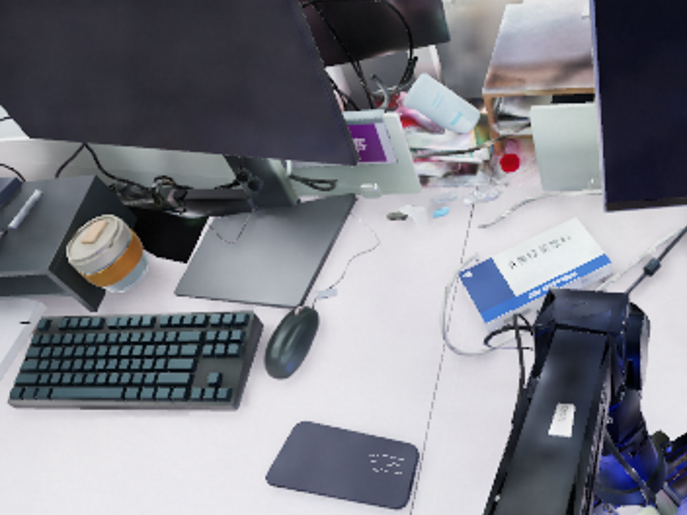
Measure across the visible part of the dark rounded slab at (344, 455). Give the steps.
Real span ≈ 7.9 cm
Endpoints: (336, 499), (350, 429)
Span in the image = √((350 − 336)² + (499 − 429)²) = 71 px
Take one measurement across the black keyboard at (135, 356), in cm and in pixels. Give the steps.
Real span ≈ 13.6 cm
Endpoints: (135, 314), (135, 409)
Span in the image = 409 − 314 = 95 px
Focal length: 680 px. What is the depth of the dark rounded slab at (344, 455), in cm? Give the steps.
Depth = focal length × real span ÷ span in the image = 680 × 7.9 ÷ 71 = 75.7 cm
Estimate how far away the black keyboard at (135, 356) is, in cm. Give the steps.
Depth = focal length × real span ÷ span in the image = 680 × 13.6 ÷ 95 = 97.3 cm
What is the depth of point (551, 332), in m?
0.462
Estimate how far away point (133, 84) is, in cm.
79.4
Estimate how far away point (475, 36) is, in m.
1.300
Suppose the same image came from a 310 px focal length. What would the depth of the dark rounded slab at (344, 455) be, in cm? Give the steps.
Depth = focal length × real span ÷ span in the image = 310 × 7.9 ÷ 71 = 34.5 cm
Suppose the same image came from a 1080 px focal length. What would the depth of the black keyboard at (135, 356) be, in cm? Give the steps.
Depth = focal length × real span ÷ span in the image = 1080 × 13.6 ÷ 95 = 154.6 cm
